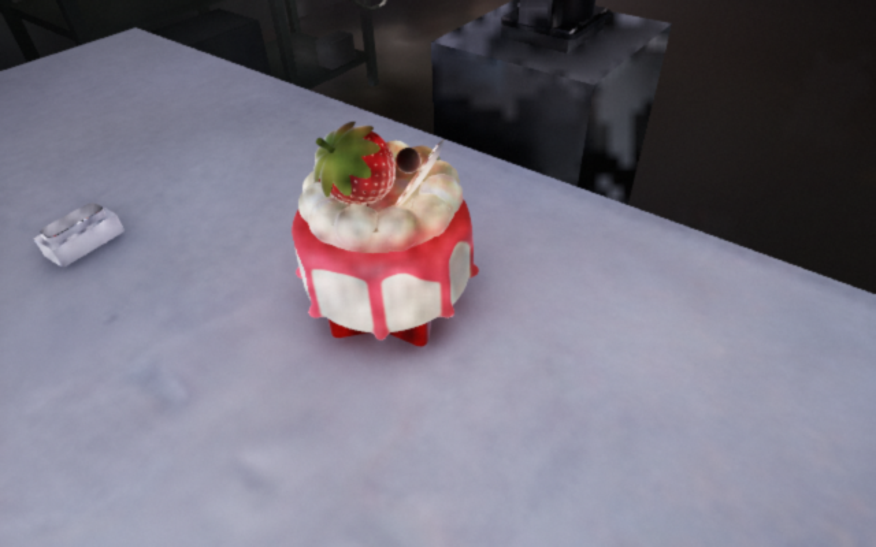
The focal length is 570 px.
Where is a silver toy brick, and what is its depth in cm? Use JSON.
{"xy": [71, 235], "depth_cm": 25.5}
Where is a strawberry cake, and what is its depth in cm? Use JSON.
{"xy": [401, 239], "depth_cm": 17.7}
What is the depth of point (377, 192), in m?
0.178
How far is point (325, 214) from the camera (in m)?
0.180
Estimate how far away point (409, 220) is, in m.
0.177
